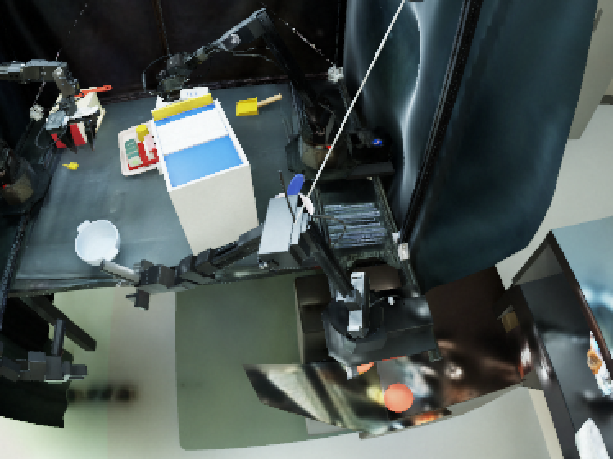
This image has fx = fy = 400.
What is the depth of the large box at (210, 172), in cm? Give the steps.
True size ≈ 16.6 cm
Opposite edges: (168, 190), (245, 158)
Apparent size = sqrt((245 - 168)^2 + (190 - 158)^2) = 83 px
Distance = focal length * true size / apparent size = 400 * 16.6 / 83 = 80.0 cm
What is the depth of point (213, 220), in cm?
82.6
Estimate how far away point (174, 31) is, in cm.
116.5
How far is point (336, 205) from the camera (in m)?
1.020
